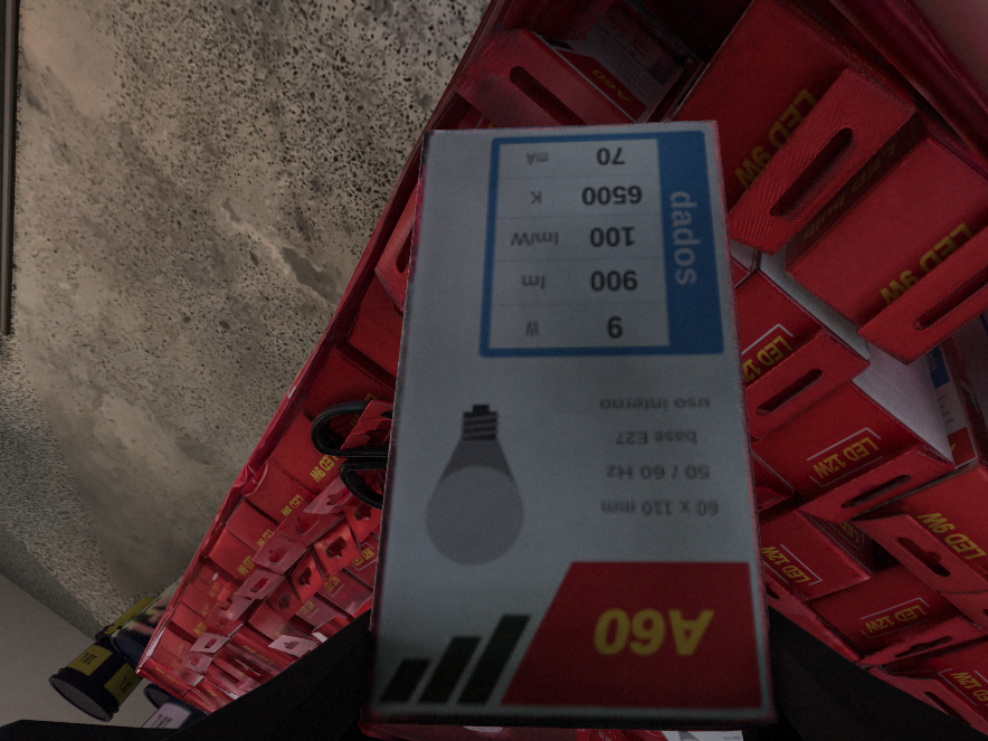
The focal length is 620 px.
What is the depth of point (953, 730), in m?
0.062
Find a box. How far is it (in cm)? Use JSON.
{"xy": [516, 497], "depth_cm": 9.8}
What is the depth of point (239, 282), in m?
1.710
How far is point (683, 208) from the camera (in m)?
0.115
